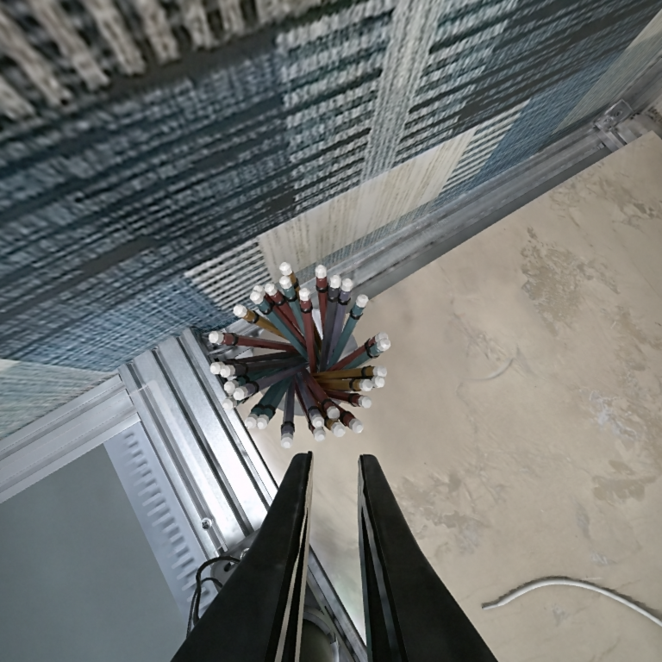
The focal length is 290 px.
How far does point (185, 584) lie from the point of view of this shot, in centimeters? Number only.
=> 28.7
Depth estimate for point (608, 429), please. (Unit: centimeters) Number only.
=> 33.3
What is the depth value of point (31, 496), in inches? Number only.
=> 11.7
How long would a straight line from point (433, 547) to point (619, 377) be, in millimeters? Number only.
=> 293
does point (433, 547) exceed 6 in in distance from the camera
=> Yes
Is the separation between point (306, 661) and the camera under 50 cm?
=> Yes
